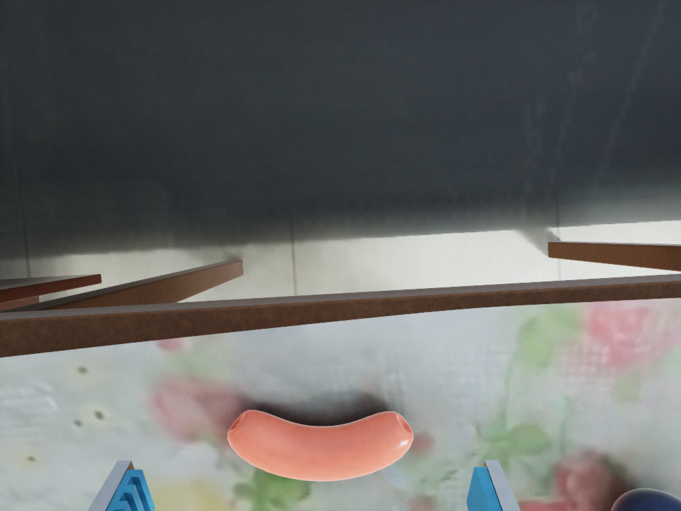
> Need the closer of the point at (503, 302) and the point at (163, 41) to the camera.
the point at (503, 302)
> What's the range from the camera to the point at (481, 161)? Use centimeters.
89.6 centimetres
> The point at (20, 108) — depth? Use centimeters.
88.9 centimetres
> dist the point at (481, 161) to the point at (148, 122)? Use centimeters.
74.6 centimetres
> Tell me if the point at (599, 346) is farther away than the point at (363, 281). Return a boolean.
false
